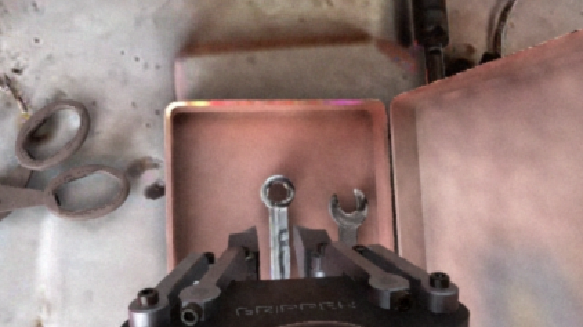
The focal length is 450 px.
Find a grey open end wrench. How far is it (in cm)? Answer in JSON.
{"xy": [354, 220], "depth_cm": 24.2}
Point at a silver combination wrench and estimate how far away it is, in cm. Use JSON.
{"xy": [276, 255], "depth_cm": 23.4}
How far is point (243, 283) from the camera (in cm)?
14.0
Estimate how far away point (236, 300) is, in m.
0.129
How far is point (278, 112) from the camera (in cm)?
24.5
